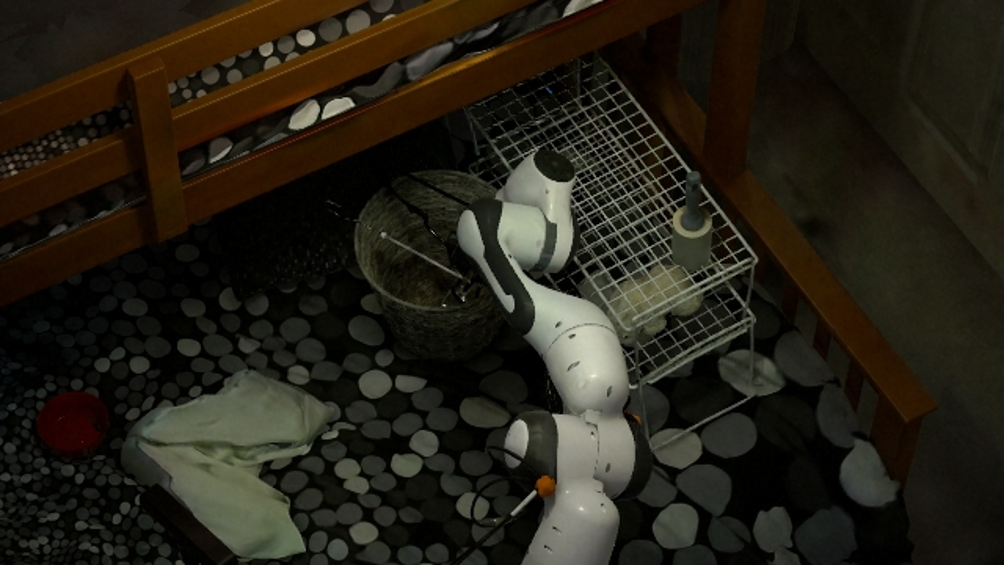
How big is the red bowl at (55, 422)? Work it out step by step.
Actual size: about 11.5 cm
Edge pixels: (50, 447), (98, 398)
Apparent size = sqrt((98 - 50)^2 + (447 - 398)^2) = 69 px
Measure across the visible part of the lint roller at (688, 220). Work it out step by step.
Actual size: about 6.1 cm
Edge pixels: (673, 220), (711, 220)
Apparent size = 711 - 673 = 38 px
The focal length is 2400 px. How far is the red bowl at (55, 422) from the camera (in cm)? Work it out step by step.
Distance from the camera = focal length * actual size / apparent size = 2400 * 11.5 / 69 = 400.0 cm
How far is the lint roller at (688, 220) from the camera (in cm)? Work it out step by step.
Distance from the camera = focal length * actual size / apparent size = 2400 * 6.1 / 38 = 385.3 cm
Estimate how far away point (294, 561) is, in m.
3.949
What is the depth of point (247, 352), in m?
4.194
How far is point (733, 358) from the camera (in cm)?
414.1
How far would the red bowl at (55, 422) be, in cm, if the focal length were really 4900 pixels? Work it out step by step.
Distance from the camera = focal length * actual size / apparent size = 4900 * 11.5 / 69 = 816.7 cm
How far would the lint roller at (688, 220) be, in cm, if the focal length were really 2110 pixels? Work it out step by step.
Distance from the camera = focal length * actual size / apparent size = 2110 * 6.1 / 38 = 338.7 cm
